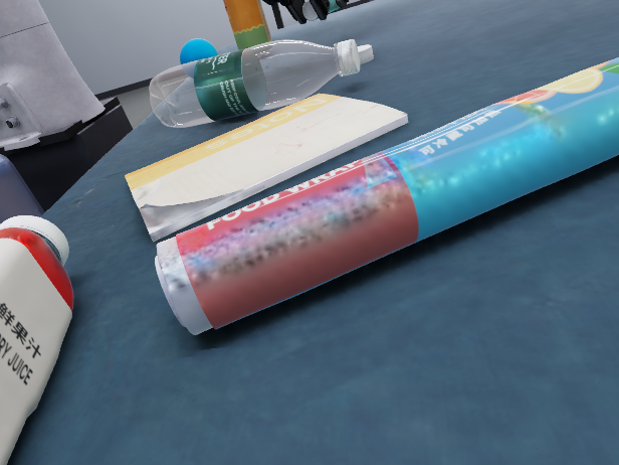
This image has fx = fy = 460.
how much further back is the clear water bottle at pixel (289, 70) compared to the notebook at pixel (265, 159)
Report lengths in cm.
10
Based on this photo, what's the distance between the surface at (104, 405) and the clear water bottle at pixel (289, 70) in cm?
36
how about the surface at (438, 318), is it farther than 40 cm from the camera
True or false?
false
